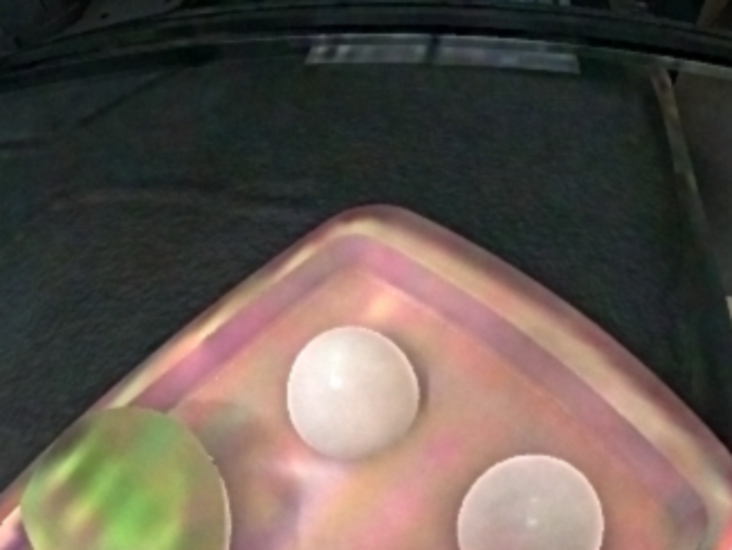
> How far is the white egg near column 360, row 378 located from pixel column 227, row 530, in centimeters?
4.7 cm.
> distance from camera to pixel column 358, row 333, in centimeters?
15.2 cm.
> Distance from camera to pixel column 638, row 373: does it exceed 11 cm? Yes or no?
Yes.
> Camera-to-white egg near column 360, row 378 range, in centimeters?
14.3 cm.
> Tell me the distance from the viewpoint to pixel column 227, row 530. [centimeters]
12.3 cm.
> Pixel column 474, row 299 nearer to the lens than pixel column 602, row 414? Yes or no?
No.
